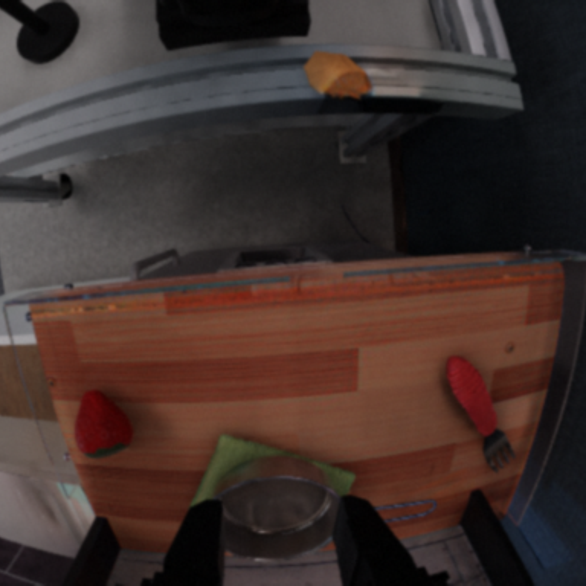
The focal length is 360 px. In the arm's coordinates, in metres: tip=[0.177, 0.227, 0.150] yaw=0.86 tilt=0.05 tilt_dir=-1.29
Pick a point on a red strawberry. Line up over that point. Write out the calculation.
Red strawberry: at (99, 425)
Going straight down, the gripper lands at: (274, 388)
Gap right in the image ≈ -0.107 m
Gap up in the image ≈ -0.015 m
Image right, in the arm's axes = (cos(yaw), sin(yaw)) = (cos(0.86), sin(0.86)) = (0.652, 0.758)
Image up, in the arm's axes = (-sin(yaw), cos(yaw)) = (-0.758, 0.652)
Move = gap right × image right + gap up × image up = -0.107 × (0.652, 0.758) + (-0.015) × (-0.758, 0.652) = (-0.058, -0.091) m
Goal = tip + move = (0.177, 0.227) + (-0.058, -0.091) = (0.119, 0.136) m
Distance to move = √((-0.058)² + (-0.091)²) = 0.108 m
Lined up before the move (within 0.02 m)? 0.108 ≥ 0.02, so no
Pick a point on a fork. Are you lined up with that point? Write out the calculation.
Fork: at (467, 392)
Going straight down, the gripper lands at: (274, 388)
Gap right in the image ≈ 0.129 m
Gap up in the image ≈ -0.001 m
Image right, in the arm's axes = (cos(yaw), sin(yaw)) = (cos(0.86), sin(0.86)) = (0.652, 0.758)
Image up, in the arm's axes = (-sin(yaw), cos(yaw)) = (-0.758, 0.652)
Move = gap right × image right + gap up × image up = 0.129 × (0.652, 0.758) + (-0.001) × (-0.758, 0.652) = (0.085, 0.097) m
Goal = tip + move = (0.177, 0.227) + (0.085, 0.097) = (0.262, 0.324) m
Distance to move = √(0.085² + 0.097²) = 0.129 m
Lined up (within 0.02 m)? 0.129 ≥ 0.02, so no
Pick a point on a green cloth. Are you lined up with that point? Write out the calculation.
Green cloth: at (228, 447)
Going straight down, the gripper lands at: (274, 388)
Gap right in the image ≈ -0.031 m
Gap up in the image ≈ -0.042 m
Image right, in the arm's axes = (cos(yaw), sin(yaw)) = (cos(0.86), sin(0.86)) = (0.652, 0.758)
Image up, in the arm's axes = (-sin(yaw), cos(yaw)) = (-0.758, 0.652)
Move = gap right × image right + gap up × image up = -0.031 × (0.652, 0.758) + (-0.042) × (-0.758, 0.652) = (0.012, -0.051) m
Goal = tip + move = (0.177, 0.227) + (0.012, -0.051) = (0.189, 0.176) m
Distance to move = √(0.012² + (-0.051)²) = 0.052 m
Lined up (within 0.02 m)? 0.052 ≥ 0.02, so no
